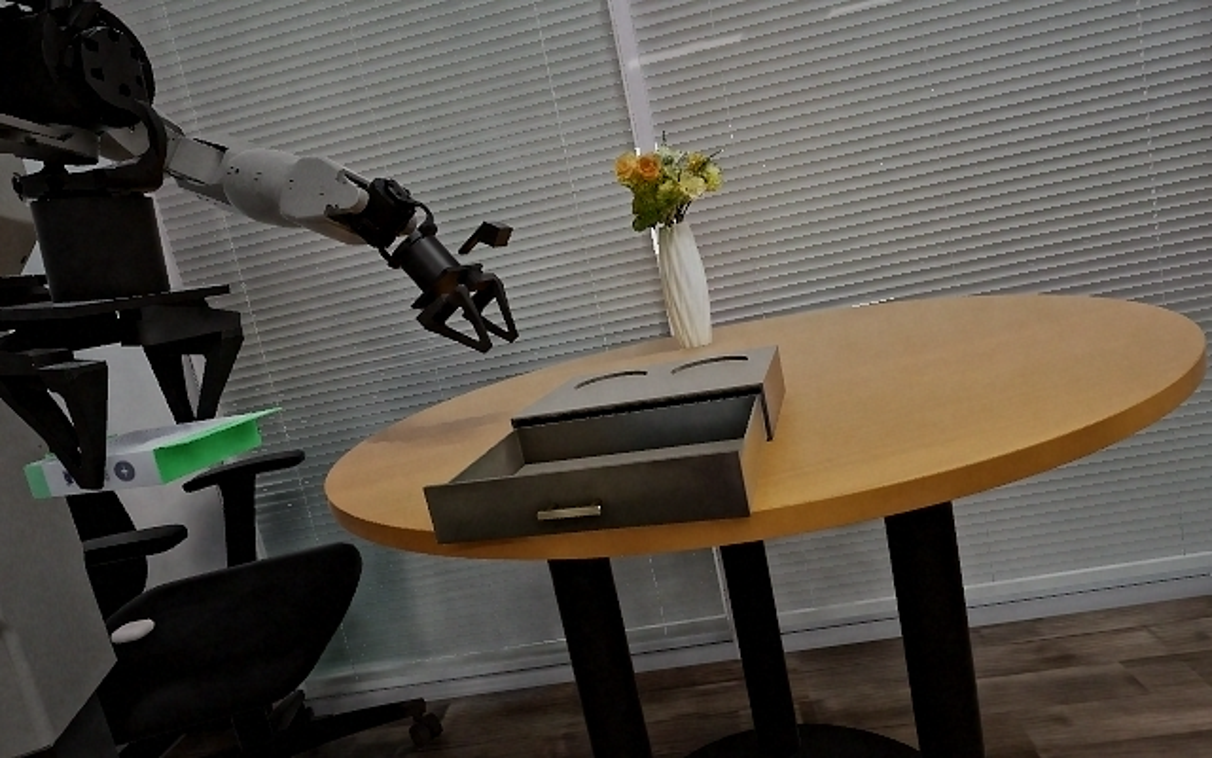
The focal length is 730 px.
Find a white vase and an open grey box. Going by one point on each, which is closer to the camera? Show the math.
White vase: pixel (682, 268), depth: about 122.1 cm
Open grey box: pixel (646, 472), depth: about 48.7 cm
Comparison: 48.7 < 122.1
Closer: open grey box
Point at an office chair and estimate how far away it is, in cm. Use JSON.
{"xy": [177, 675], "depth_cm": 111.8}
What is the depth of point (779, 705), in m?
1.27
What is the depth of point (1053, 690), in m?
1.33
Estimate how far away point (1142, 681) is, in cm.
130.4
